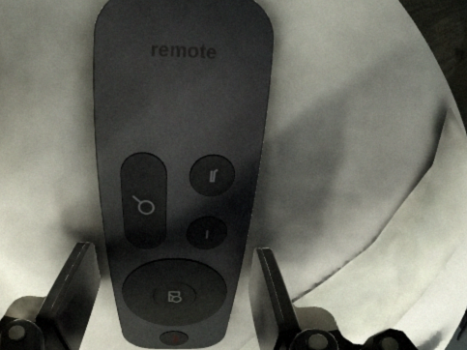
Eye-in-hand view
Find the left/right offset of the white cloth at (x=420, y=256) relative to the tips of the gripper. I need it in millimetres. 138 mm to the right.
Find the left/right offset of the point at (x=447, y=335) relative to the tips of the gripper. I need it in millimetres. 347 mm to the right.
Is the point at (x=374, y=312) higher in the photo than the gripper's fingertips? No.
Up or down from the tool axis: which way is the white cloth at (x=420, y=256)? Down.
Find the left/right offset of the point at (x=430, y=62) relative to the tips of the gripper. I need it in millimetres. 102 mm to the right.
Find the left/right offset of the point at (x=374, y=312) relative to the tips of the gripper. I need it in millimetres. 121 mm to the right.
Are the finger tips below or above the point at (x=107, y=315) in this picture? Above.
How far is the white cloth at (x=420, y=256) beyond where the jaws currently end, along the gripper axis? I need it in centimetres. 0.7 cm.
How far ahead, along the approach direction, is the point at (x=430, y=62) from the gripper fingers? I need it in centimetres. 0.5 cm.
